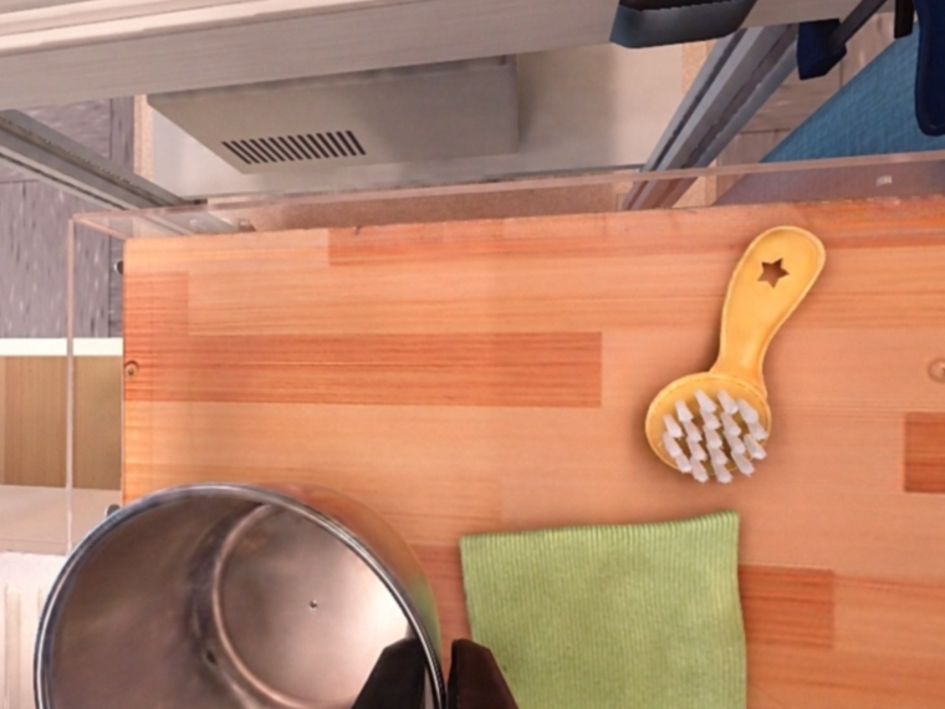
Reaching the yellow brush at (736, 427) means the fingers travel 9.5 cm right, 6.9 cm up and 1.5 cm forward.
